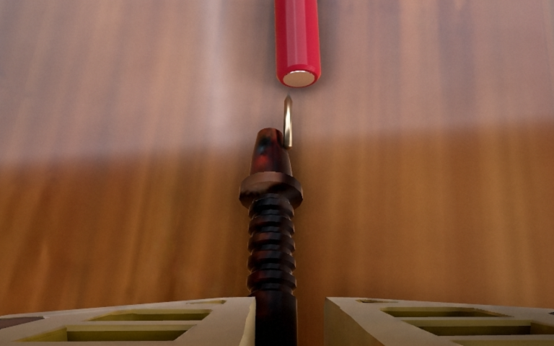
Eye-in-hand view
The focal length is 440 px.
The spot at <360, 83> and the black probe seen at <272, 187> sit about 4.2 cm from each other.
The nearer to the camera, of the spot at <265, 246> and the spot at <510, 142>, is the spot at <265, 246>.
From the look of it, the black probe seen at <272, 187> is 8.2 cm from the camera.
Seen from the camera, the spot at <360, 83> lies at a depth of 10.7 cm.
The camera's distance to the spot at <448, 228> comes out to 9.7 cm.
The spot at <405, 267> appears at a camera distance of 9.5 cm.
